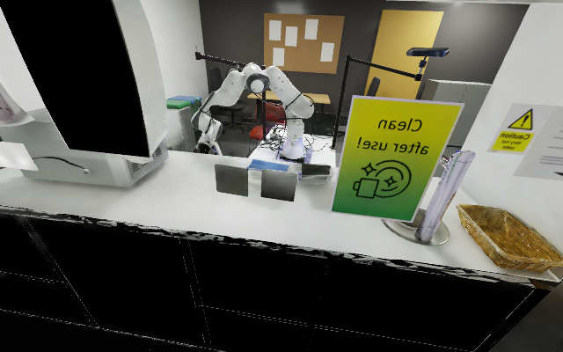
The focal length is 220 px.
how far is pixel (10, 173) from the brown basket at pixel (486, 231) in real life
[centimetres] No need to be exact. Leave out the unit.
187

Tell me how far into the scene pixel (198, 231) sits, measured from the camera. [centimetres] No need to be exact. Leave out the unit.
69

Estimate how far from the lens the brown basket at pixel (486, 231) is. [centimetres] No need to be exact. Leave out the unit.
75

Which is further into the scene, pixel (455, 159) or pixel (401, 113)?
pixel (455, 159)

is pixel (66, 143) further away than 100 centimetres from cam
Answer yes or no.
No.

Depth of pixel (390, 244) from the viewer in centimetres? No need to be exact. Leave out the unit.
68

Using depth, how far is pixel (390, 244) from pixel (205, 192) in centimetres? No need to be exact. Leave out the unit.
69

